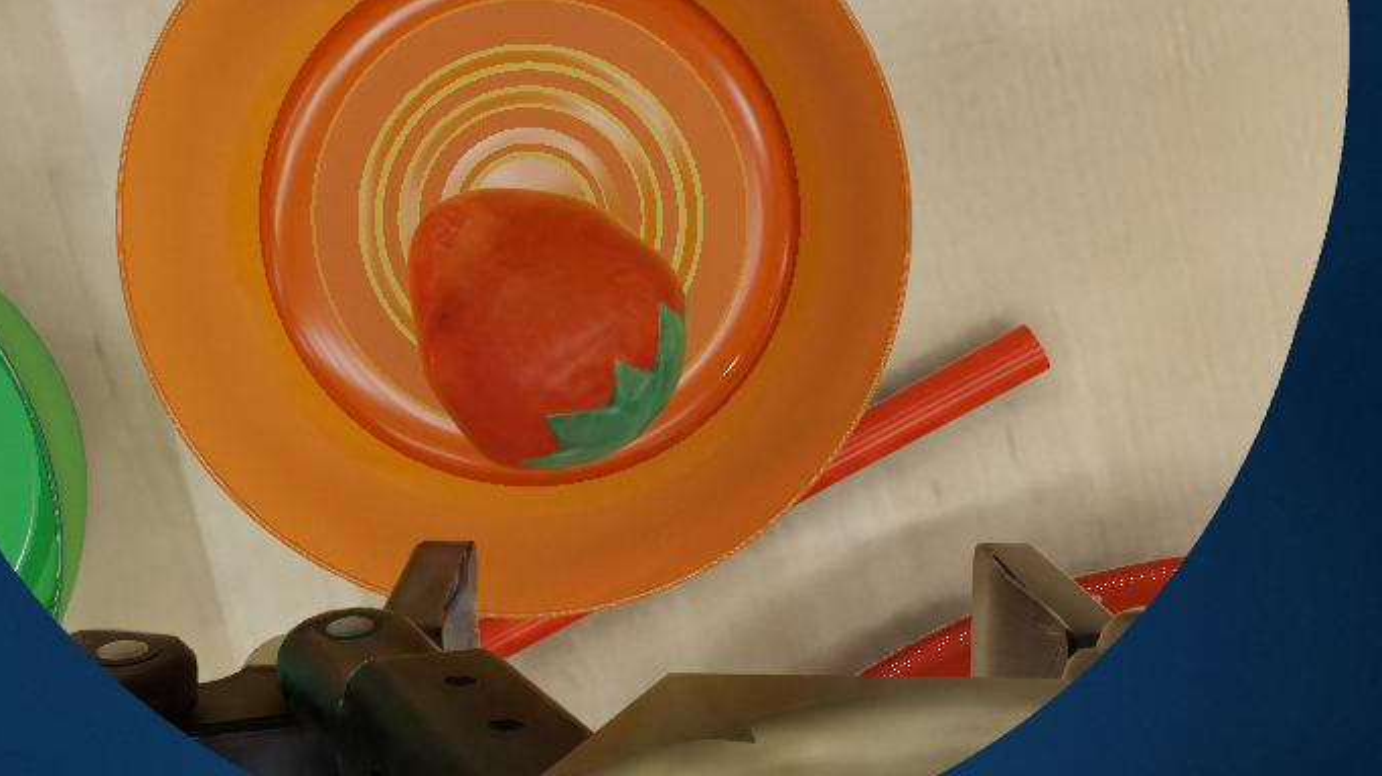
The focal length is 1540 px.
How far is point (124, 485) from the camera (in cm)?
28.6
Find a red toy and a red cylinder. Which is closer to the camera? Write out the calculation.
Red toy: at (602, 347), depth: about 23.5 cm
Red cylinder: at (959, 379), depth: about 27.3 cm
Comparison: 23.5 < 27.3
Closer: red toy
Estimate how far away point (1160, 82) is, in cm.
27.6
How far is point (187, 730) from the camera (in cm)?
12.5
